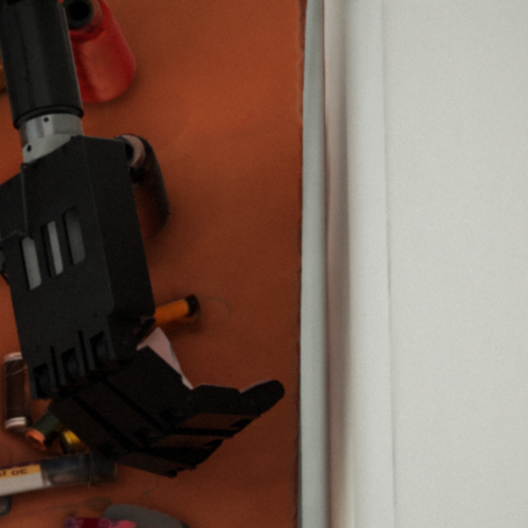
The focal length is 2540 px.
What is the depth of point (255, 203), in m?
1.967
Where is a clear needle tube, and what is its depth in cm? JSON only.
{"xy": [4, 482], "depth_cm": 185.1}
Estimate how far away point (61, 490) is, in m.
1.876
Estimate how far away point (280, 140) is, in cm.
198.8
